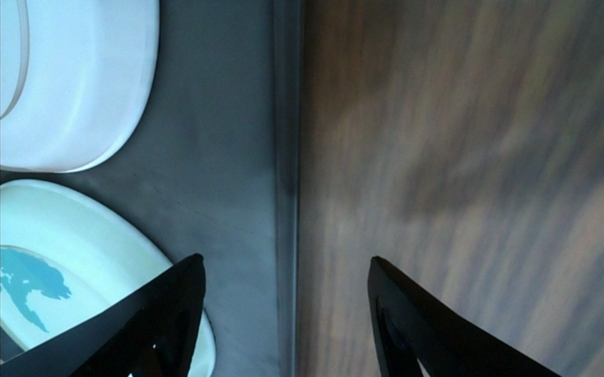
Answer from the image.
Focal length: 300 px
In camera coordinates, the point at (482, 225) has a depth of 4 inches.
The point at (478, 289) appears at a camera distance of 4 inches.
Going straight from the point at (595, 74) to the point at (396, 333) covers 3 inches.
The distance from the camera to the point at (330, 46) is 4 inches.
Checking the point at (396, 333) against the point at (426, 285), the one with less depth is the point at (396, 333).
